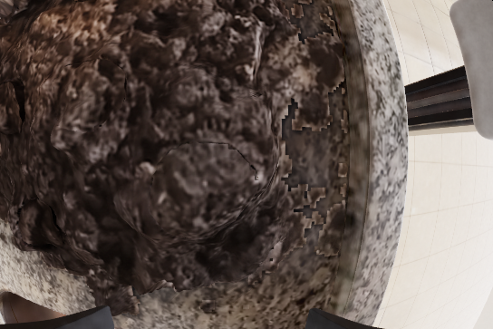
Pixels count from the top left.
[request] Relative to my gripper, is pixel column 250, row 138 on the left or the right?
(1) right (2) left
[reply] 1
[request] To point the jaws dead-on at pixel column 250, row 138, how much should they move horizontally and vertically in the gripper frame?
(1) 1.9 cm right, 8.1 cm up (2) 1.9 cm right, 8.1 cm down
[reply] 1
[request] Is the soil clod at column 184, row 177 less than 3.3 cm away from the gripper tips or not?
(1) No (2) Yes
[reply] 1
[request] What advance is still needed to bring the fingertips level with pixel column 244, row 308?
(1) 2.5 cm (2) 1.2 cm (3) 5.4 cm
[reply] 3
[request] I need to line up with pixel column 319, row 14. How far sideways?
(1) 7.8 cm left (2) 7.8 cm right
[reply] 2
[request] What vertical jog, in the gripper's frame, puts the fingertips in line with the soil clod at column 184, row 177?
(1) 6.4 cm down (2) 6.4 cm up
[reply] 2
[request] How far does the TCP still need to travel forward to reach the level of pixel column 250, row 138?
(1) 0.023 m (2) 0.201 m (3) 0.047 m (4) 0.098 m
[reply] 1
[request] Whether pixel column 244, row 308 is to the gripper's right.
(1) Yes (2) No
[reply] 1
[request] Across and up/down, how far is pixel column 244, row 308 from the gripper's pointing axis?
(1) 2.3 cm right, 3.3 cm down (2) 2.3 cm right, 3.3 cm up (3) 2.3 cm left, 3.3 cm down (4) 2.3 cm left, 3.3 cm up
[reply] 1
